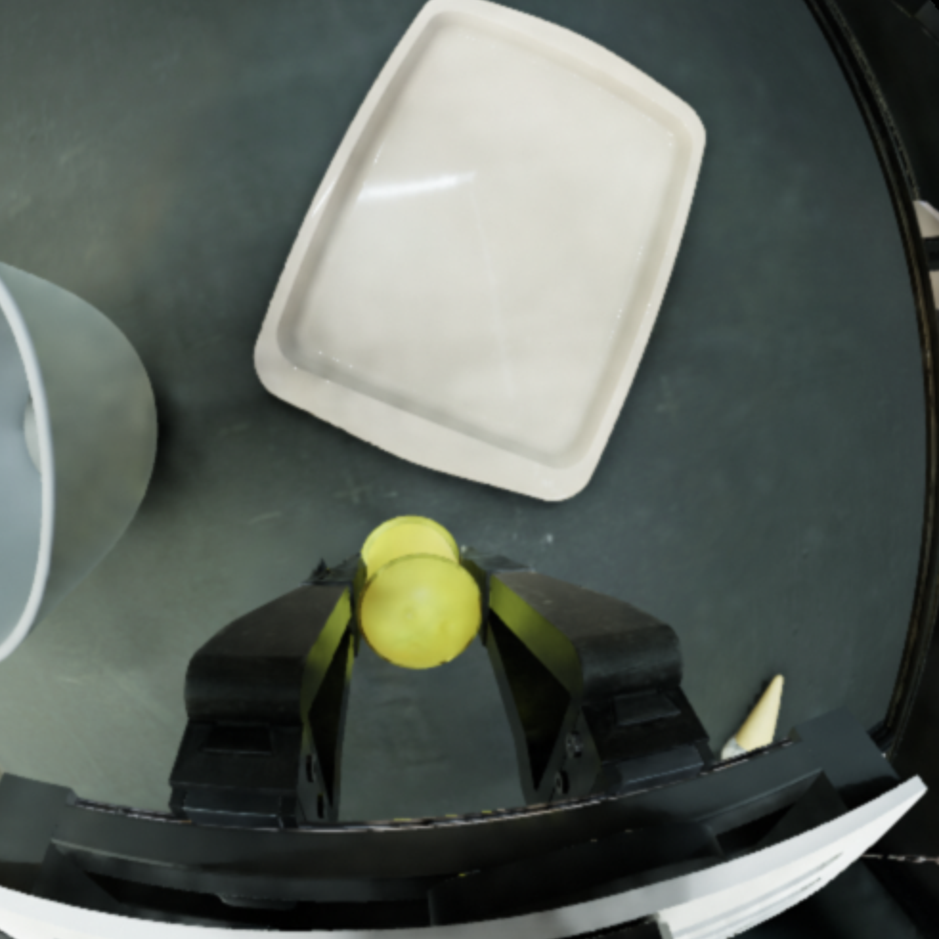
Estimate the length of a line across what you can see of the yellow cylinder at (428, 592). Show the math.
Actual size ≈ 3.1 cm
Opposite edges: (360, 592), (479, 592)
Apparent size = 479 − 360 = 119 px
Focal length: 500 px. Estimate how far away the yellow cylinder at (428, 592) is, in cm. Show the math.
Depth = focal length × actual size / apparent size = 500 × 3.1 / 119 = 13.0 cm
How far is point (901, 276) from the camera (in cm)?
19.9
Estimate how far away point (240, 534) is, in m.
0.213
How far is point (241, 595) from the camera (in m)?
0.220
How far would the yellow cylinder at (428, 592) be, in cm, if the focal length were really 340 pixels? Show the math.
Depth = focal length × actual size / apparent size = 340 × 3.1 / 119 = 8.9 cm
